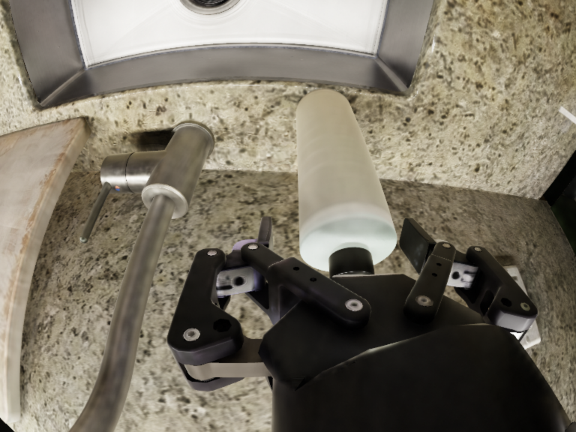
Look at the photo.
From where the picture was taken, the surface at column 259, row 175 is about 0.325 m away.
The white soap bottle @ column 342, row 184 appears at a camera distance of 0.148 m.
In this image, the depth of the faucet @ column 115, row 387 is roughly 0.110 m.
